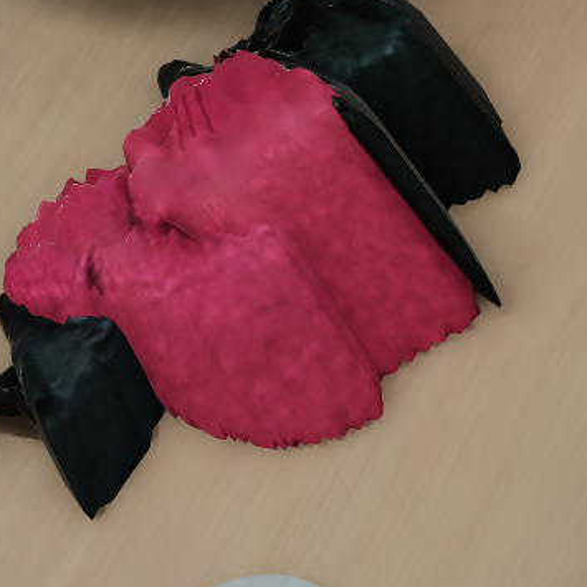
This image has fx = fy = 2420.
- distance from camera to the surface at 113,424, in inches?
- 32.6 in or so.
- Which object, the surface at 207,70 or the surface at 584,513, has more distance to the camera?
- The surface at 207,70 sits farther back.
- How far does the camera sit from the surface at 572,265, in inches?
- It's about 32.5 in away.
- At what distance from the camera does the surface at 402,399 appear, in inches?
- Somewhere near 32.0 in.
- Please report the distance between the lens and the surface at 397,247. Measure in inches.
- Approximately 32.5 in.
